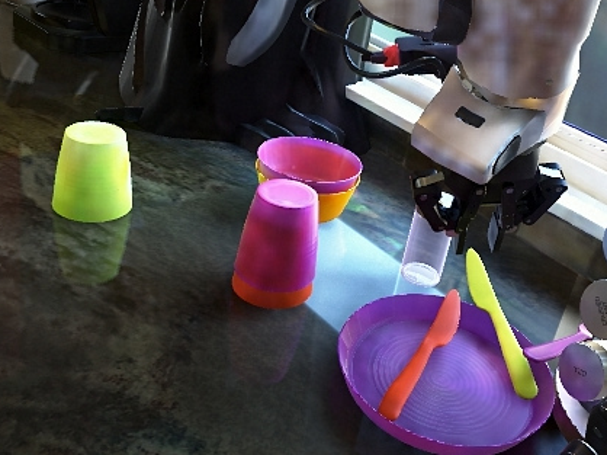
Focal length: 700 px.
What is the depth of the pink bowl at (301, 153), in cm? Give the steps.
Physical size: about 11.8 cm
Edge pixels: (258, 149), (357, 178)
Size in pixels = sqrt((357 - 258)^2 + (178 - 149)^2) = 103 px
Distance = focal length * physical size / size in pixels = 700 * 11.8 / 103 = 80.2 cm
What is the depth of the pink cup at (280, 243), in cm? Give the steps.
Physical size: about 10.3 cm
Edge pixels: (269, 292), (296, 181)
Size in pixels = sqrt((296 - 269)^2 + (292 - 181)^2) = 114 px
Distance = focal length * physical size / size in pixels = 700 * 10.3 / 114 = 63.2 cm
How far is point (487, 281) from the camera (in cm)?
68.3
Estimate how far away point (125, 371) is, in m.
0.526
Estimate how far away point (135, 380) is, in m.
0.521
